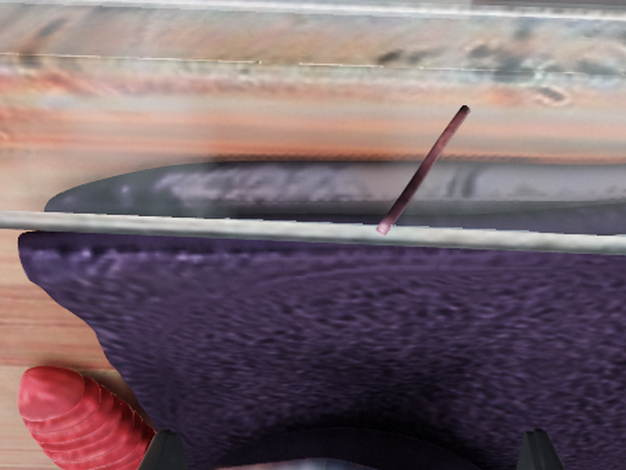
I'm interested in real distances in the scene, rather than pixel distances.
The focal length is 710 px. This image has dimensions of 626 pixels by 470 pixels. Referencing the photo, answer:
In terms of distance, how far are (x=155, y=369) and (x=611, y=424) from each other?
0.288ft

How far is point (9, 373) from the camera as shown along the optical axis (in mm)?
156

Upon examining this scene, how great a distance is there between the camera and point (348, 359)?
0.385 ft

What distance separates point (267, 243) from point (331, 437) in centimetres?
6.1

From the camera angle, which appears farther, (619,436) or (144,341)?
(619,436)

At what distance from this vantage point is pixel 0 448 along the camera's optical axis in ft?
0.625

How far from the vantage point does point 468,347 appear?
112 mm

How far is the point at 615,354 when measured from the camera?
11.4 centimetres

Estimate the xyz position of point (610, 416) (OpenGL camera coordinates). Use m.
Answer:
(0.057, -0.035, -0.133)

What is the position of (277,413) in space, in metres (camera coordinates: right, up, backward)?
(-0.007, -0.036, -0.143)

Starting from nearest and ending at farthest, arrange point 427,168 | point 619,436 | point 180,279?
point 427,168 → point 180,279 → point 619,436

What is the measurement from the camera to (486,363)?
12.0 centimetres

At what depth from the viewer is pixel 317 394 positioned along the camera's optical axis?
0.446ft

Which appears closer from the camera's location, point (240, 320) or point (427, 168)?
point (427, 168)

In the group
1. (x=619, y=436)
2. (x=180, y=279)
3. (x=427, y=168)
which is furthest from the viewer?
(x=619, y=436)

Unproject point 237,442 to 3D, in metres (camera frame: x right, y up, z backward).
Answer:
(-0.015, -0.043, -0.149)

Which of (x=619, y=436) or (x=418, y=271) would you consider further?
(x=619, y=436)

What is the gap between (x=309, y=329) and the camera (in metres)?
0.105

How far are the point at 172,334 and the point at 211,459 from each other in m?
0.060

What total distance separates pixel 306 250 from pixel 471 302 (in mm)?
25

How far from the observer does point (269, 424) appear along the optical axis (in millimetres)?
144

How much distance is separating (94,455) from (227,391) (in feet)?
0.134

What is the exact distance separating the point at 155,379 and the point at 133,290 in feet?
0.124
